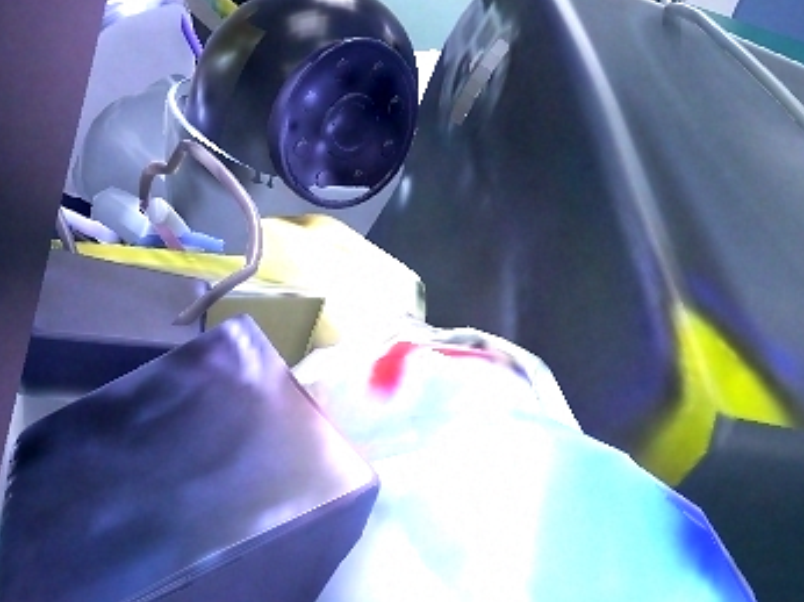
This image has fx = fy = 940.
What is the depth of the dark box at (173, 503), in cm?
17.6
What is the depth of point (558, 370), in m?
0.302
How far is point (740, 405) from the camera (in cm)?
25.0
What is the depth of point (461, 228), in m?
0.386
